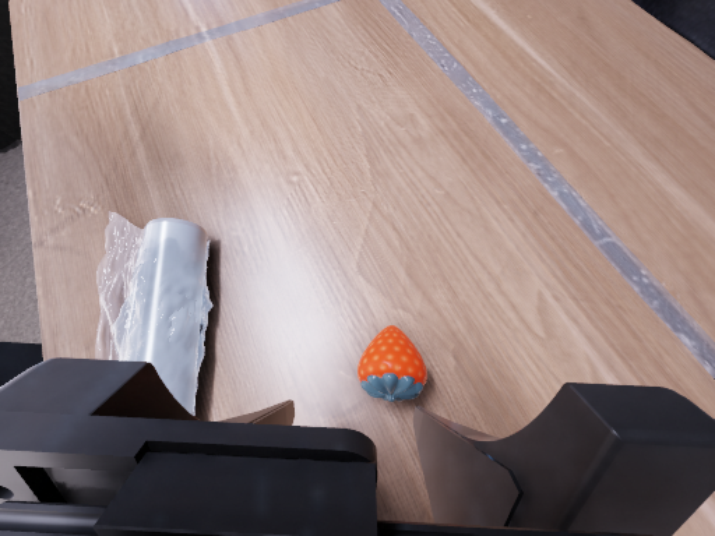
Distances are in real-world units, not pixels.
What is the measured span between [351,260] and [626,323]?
227mm

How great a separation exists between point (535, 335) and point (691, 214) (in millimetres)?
195

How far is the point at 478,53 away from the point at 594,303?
0.301m

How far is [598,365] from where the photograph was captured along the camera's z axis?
210mm

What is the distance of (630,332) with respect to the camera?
21.7 cm

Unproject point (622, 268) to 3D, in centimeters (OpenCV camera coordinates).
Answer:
(22.5, 0.1, 23.4)

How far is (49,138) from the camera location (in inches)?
11.42

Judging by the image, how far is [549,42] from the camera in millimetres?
327

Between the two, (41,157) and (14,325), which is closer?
(41,157)

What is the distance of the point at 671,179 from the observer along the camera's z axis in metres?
0.262

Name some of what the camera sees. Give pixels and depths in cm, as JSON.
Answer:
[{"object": "red toy fruit", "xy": [397, 358], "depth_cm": 17.1}]

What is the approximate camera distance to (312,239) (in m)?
0.248

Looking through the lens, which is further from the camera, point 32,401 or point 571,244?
point 571,244

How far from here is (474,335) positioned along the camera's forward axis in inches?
8.58

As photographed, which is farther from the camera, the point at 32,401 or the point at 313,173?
the point at 313,173

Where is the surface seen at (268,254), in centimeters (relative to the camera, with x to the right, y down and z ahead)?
(-7.8, -1.2, 24.3)

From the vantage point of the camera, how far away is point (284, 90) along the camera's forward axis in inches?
12.12

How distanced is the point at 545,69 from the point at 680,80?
0.145 meters
